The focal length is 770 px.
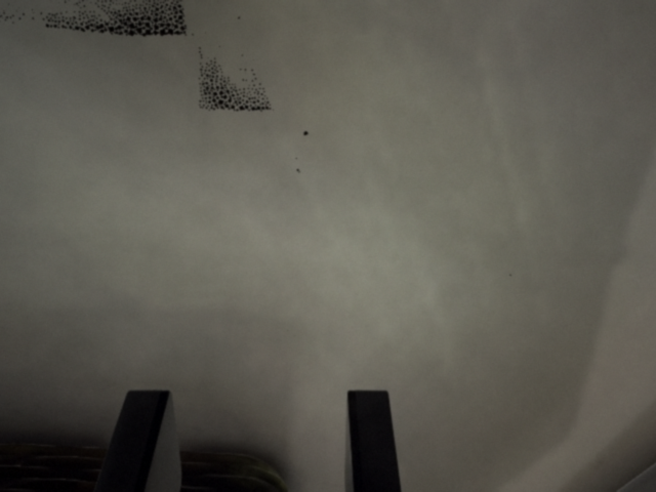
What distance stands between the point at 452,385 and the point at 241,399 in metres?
0.067

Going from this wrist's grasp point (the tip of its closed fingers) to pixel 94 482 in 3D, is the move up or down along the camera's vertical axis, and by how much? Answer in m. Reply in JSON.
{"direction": "down", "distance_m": 0.040}

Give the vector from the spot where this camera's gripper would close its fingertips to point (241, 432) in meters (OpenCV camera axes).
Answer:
(-0.017, 0.029, 0.121)

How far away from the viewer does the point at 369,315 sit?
230 millimetres

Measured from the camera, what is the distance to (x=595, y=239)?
22.0 cm

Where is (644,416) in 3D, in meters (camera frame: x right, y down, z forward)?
(0.104, 0.056, 0.255)

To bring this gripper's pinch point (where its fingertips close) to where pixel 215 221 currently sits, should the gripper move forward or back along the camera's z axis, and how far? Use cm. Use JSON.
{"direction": "forward", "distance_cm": 8.1}

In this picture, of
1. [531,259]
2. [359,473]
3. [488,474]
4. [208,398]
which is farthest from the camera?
[488,474]

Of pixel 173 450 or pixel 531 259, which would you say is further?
pixel 531 259

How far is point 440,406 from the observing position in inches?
9.83

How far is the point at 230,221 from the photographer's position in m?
0.212

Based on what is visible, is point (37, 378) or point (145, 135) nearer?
point (145, 135)

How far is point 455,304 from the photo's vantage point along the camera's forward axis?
229 mm

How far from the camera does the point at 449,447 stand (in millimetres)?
259

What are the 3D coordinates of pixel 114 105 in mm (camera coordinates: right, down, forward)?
(-54, -35, 194)

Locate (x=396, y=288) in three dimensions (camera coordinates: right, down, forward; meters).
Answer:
(0.020, 0.012, 0.226)

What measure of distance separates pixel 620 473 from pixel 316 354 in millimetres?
118

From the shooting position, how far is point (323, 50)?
0.189 meters

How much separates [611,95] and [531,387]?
97mm

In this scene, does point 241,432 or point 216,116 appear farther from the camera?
point 241,432

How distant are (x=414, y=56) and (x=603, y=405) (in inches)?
5.28

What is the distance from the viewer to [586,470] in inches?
10.52

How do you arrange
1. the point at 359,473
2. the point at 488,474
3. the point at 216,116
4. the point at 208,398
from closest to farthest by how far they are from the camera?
the point at 359,473 < the point at 216,116 < the point at 208,398 < the point at 488,474

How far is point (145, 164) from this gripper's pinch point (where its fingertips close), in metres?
0.096

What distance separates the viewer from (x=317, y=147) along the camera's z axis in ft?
0.663

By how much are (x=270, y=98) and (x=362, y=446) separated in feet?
0.350

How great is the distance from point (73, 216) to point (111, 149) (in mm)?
24
